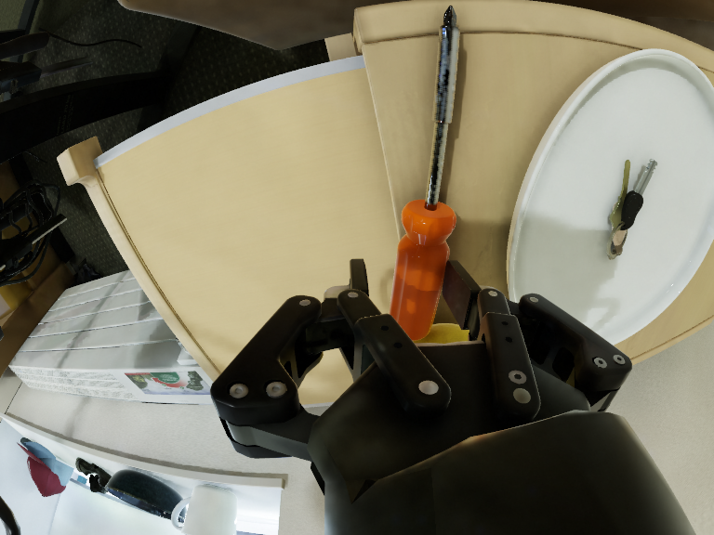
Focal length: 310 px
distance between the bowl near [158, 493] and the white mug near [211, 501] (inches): 6
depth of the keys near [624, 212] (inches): 6
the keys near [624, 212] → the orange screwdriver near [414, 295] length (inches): 6
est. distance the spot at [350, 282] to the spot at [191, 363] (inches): 18
